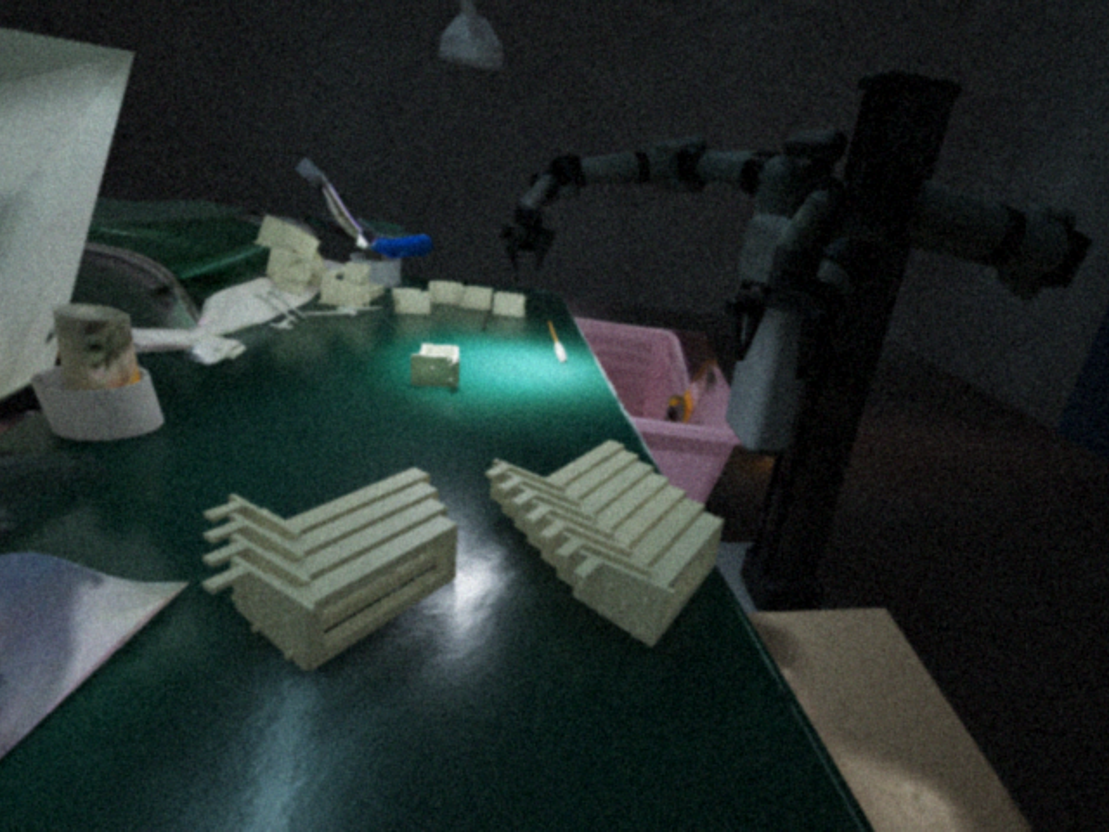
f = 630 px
At its longest, the bottle measures roughly eight centimetres.
The distance between the camera and the bottle comes out to fifty-seven centimetres.
The camera depth at the cream-white slatted block at pixel <661, 605> is forty-two centimetres.
